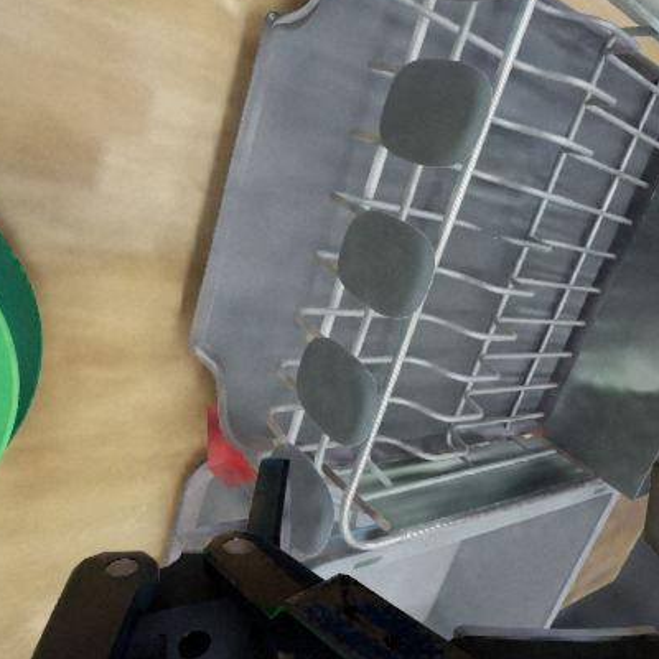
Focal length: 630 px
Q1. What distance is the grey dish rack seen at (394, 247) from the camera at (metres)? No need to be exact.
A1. It's 0.25 m away.

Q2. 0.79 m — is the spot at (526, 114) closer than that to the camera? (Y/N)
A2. Y.

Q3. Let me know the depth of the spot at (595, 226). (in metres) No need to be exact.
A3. That's 0.49 m.

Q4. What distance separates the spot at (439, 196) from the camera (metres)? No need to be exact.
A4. 0.40 m, roughly.

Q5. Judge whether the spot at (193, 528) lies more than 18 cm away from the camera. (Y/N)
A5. Y.

